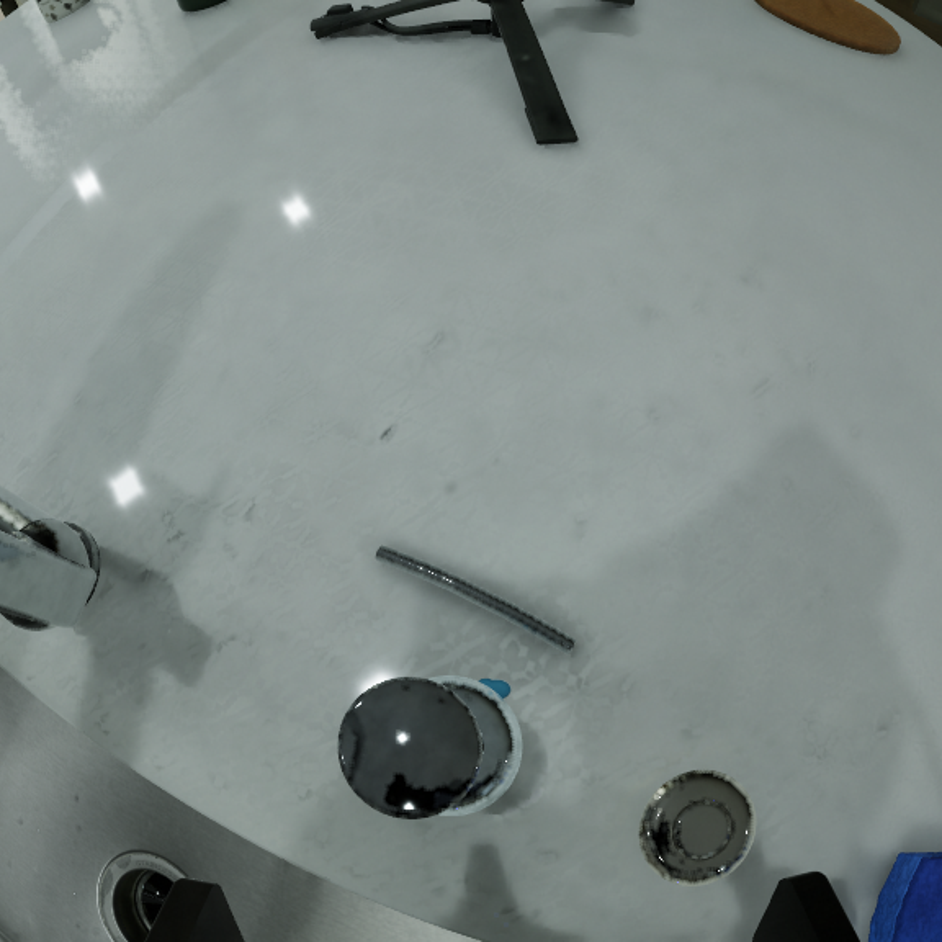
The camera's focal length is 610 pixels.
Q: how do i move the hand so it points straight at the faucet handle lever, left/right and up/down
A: 14.5 cm left and 2.6 cm up
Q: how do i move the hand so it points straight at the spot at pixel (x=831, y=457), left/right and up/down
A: 15.7 cm right and 3.6 cm up
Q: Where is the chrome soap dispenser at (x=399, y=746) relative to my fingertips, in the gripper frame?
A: 2.5 cm left, 1.1 cm down and 5.3 cm forward
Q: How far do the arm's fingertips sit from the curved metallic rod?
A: About 14.5 cm
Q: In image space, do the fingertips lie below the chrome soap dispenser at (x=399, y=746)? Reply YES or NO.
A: YES
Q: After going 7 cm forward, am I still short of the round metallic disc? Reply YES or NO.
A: YES
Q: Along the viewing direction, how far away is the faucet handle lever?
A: About 14.8 cm
